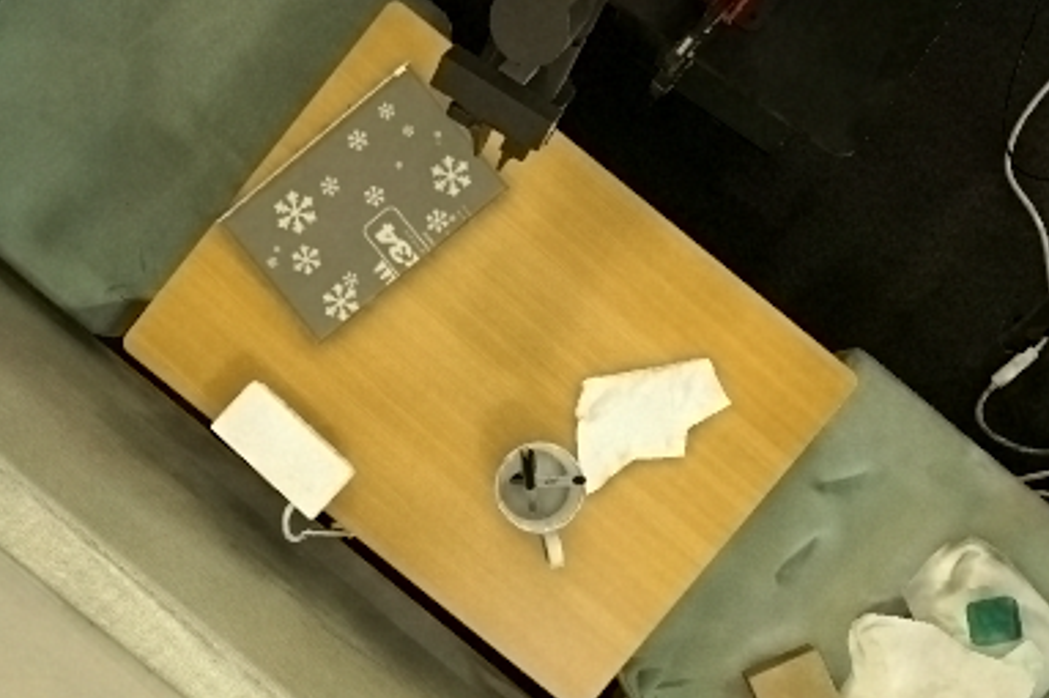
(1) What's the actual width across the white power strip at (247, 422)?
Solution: 0.07 metres
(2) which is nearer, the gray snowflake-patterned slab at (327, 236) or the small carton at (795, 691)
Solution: the gray snowflake-patterned slab
